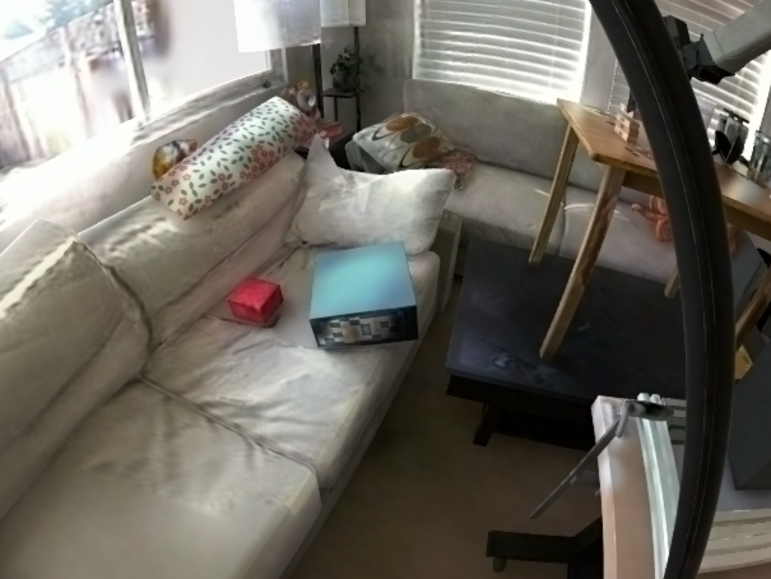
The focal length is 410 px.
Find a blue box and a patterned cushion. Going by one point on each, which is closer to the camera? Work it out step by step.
Blue box: pixel (377, 333), depth ≈ 102.7 cm
Patterned cushion: pixel (394, 144), depth ≈ 158.2 cm
Depths: 102.7 < 158.2
Closer: blue box
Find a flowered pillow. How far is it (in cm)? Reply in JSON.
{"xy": [230, 160], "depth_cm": 121.1}
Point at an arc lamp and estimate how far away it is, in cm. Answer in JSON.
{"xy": [261, 10], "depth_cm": 120.8}
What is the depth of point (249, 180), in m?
1.293
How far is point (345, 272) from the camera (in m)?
1.116
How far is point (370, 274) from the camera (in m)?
1.089
